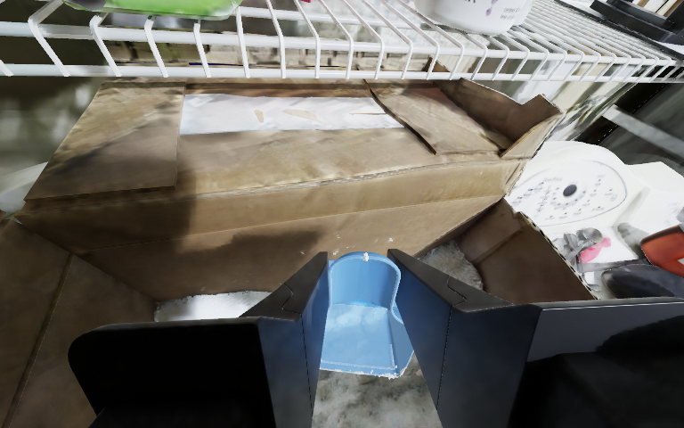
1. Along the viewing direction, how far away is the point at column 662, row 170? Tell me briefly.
About 24.0 inches from the camera.
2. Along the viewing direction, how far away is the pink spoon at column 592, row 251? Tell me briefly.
About 19.4 inches from the camera.
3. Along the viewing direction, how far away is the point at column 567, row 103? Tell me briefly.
About 30.9 inches from the camera.
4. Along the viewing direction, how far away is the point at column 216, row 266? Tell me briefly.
About 6.6 inches from the camera.
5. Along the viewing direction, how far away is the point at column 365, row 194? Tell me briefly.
About 5.9 inches from the camera.
